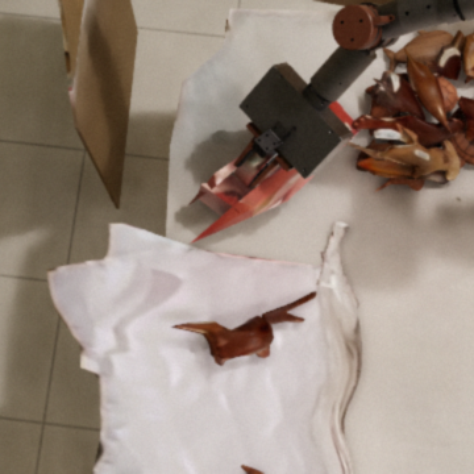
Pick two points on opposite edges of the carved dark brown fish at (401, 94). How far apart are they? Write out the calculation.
Physical span ≈ 5.1 cm
Endpoints: (391, 110), (409, 83)
Span in pixels = √((409 − 391)² + (110 − 83)²) = 32 px
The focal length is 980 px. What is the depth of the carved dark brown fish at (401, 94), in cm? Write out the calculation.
Depth = focal length × physical span / span in pixels = 980 × 5.1 / 32 = 156.2 cm
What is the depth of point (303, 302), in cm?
149.6
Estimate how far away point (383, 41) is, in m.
1.249
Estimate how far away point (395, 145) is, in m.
1.556
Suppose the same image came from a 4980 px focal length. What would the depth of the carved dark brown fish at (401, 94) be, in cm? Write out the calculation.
Depth = focal length × physical span / span in pixels = 4980 × 5.1 / 32 = 793.7 cm
